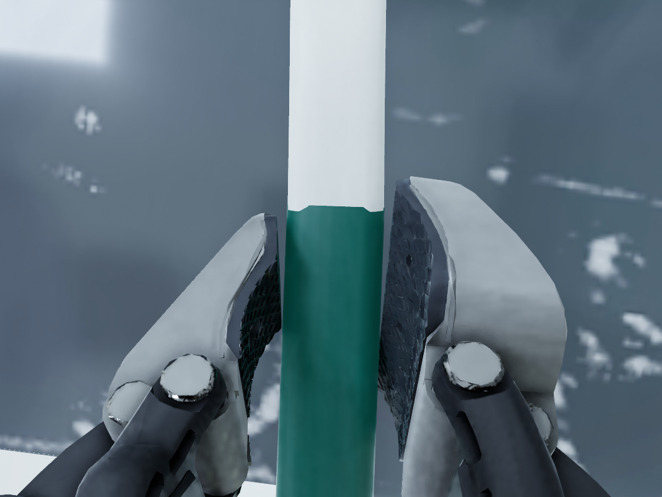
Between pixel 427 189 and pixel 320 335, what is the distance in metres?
0.040

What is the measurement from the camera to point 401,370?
121mm

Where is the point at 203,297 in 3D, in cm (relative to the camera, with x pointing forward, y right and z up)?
(10.7, -2.2, -0.9)

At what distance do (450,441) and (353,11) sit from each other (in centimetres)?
8.1

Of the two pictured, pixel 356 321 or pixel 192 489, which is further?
pixel 356 321

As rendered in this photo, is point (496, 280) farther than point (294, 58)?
No

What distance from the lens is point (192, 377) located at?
85mm

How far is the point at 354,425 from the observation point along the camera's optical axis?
0.125 metres

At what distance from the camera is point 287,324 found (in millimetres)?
126

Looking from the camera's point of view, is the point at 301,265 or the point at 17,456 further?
the point at 17,456

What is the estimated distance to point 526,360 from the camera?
0.091 m

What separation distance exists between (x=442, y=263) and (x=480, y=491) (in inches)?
1.24

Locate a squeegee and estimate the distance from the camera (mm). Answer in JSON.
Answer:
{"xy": [329, 199], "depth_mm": 122}

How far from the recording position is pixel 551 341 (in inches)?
3.50

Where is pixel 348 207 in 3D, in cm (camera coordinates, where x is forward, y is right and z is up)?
(12.2, 0.3, 0.8)

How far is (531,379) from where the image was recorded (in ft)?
0.308

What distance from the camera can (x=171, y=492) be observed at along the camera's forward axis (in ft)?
0.248

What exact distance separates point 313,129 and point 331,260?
0.026 meters
